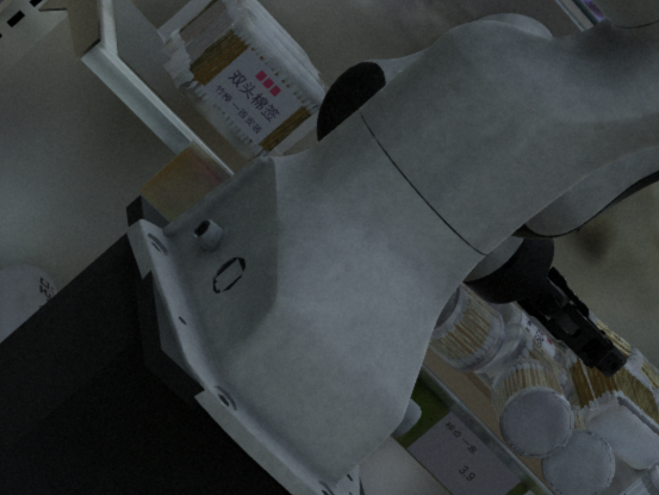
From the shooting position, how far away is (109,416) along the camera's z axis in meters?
1.13

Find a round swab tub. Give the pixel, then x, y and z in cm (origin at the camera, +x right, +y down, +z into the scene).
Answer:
(529, 419), at (15.9, 13.6, 165.4)

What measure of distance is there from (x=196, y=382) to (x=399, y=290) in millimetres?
133

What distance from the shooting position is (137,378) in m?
1.13

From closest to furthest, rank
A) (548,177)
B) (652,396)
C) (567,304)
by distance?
(548,177) < (567,304) < (652,396)

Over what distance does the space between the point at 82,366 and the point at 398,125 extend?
0.21 meters

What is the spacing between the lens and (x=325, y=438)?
108.7 centimetres

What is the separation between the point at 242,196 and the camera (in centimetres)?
116.1

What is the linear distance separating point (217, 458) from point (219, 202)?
143mm

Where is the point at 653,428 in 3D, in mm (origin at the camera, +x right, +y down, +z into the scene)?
(262, 147, 1683)

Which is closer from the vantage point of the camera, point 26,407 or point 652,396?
point 26,407

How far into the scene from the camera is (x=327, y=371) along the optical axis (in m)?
1.08

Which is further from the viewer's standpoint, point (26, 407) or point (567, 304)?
point (567, 304)

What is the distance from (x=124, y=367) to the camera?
1.12 meters

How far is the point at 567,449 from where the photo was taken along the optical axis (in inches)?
66.02

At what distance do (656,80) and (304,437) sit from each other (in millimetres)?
270

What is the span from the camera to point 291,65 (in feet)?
5.17

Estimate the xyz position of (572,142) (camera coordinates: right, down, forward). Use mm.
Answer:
(131, -57, 1123)
